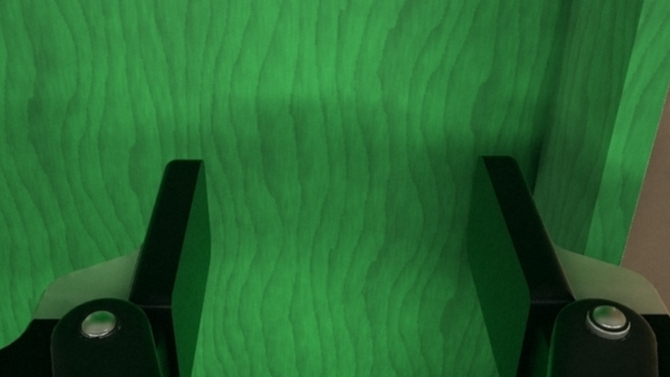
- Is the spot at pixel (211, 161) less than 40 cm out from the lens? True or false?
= True.
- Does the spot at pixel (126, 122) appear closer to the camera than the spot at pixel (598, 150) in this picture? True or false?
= False.
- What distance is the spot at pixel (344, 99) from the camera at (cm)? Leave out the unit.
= 17.6
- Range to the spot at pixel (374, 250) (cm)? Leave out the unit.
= 20.1
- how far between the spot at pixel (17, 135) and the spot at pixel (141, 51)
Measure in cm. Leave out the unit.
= 3.8
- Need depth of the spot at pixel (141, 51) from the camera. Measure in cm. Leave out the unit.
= 16.7
